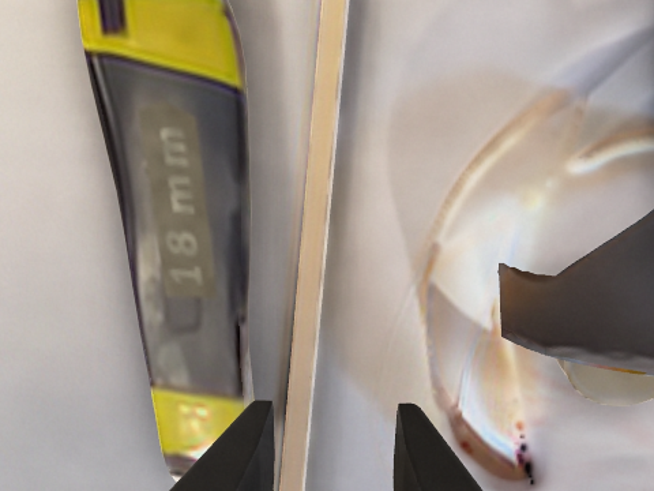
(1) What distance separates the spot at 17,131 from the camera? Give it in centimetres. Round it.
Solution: 21 cm
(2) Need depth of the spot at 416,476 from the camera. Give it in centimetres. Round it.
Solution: 8 cm
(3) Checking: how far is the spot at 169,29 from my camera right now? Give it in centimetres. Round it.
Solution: 19 cm
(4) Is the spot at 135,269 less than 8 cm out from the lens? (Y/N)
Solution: N
